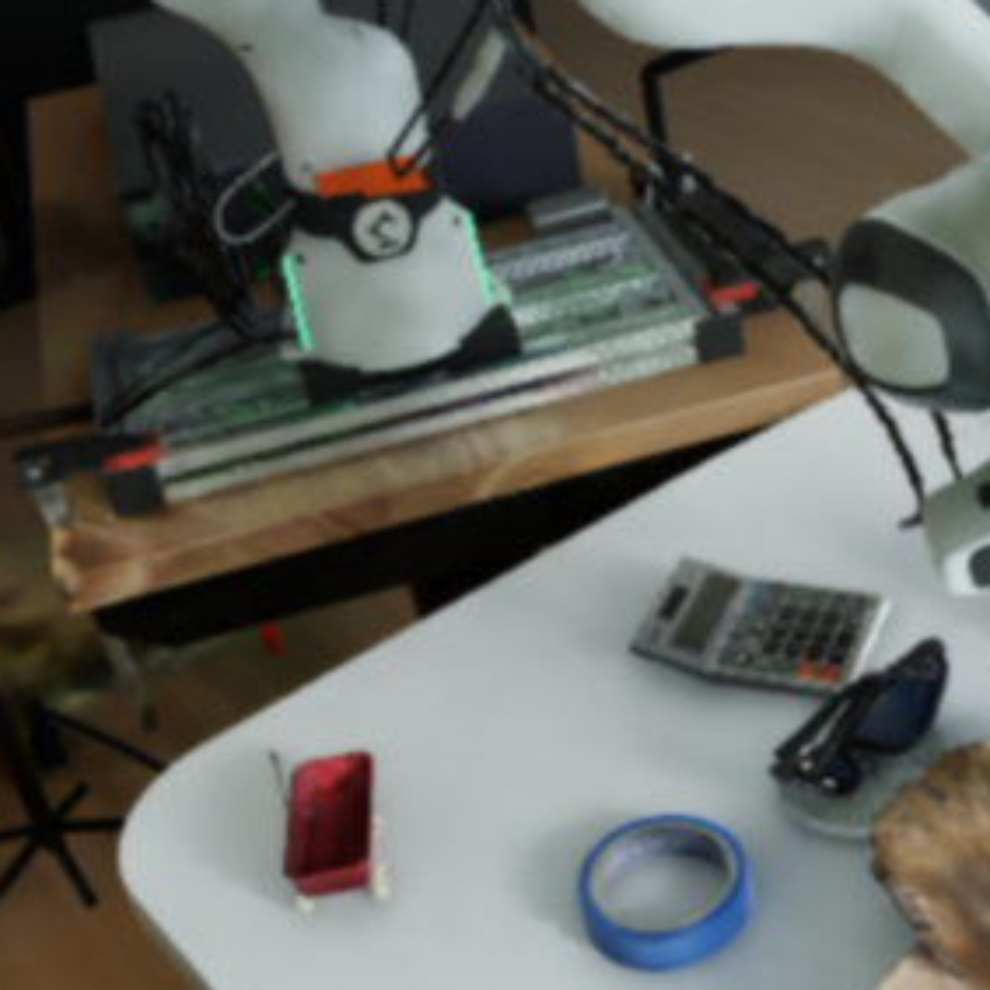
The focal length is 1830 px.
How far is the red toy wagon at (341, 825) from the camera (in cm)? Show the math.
Actual size: about 5.4 cm
Edge pixels: (287, 832), (380, 821)
Apparent size = sqrt((380 - 287)^2 + (832 - 821)^2) = 94 px
Depth = focal length * actual size / apparent size = 1830 * 5.4 / 94 = 105.1 cm
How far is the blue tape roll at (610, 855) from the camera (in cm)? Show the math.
Actual size: about 9.3 cm
Edge pixels: (578, 893), (752, 893)
Apparent size = 752 - 578 = 174 px
Depth = focal length * actual size / apparent size = 1830 * 9.3 / 174 = 97.8 cm
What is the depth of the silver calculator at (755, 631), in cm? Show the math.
Actual size: about 14.1 cm
Edge pixels: (650, 611), (867, 654)
Apparent size = sqrt((867 - 650)^2 + (654 - 611)^2) = 221 px
Depth = focal length * actual size / apparent size = 1830 * 14.1 / 221 = 116.8 cm
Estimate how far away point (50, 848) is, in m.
2.228
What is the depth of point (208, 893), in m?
1.062
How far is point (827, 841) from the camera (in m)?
1.017
